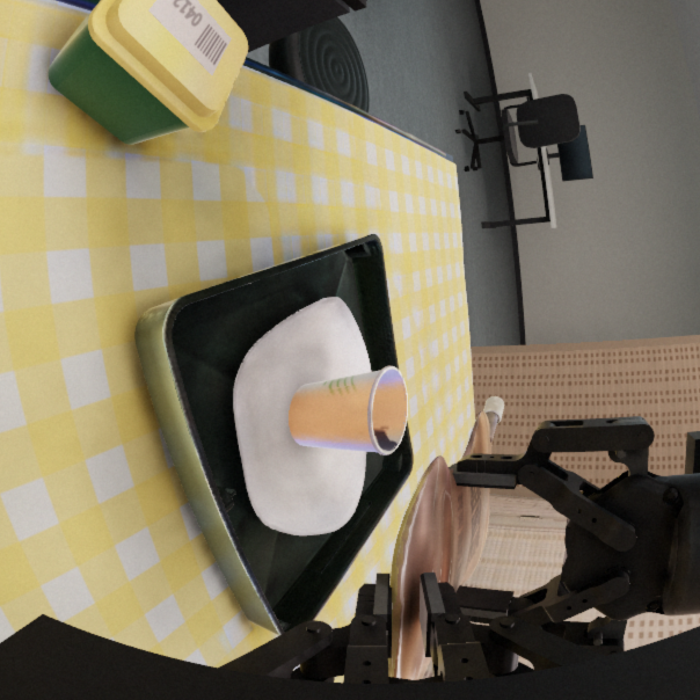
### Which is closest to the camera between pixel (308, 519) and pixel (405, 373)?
Pixel (308, 519) sits closer.

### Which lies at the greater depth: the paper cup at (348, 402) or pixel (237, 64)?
That would be the paper cup at (348, 402).

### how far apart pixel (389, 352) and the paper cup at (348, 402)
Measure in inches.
Around 6.0 inches, point to point.

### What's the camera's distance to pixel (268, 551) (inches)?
The camera is 13.3 inches from pixel (268, 551).

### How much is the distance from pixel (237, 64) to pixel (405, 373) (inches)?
My estimate is 17.8 inches.

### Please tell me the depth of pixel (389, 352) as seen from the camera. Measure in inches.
Roughly 18.7 inches from the viewpoint.

